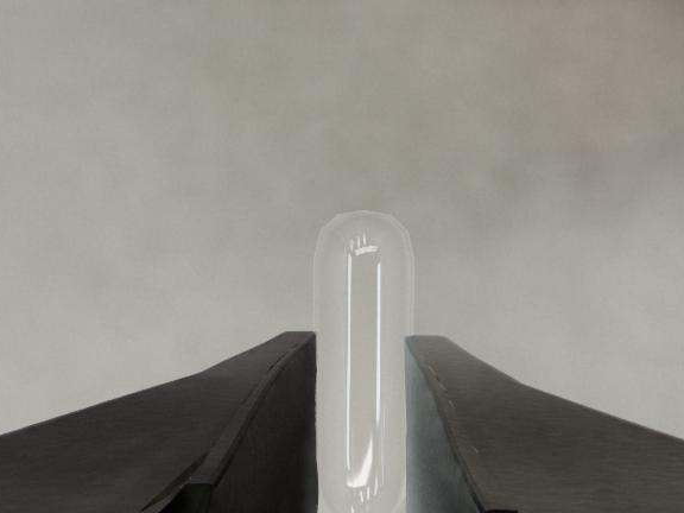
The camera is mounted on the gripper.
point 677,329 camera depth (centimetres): 16.8
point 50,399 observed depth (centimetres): 18.0
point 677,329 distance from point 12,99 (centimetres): 15.7
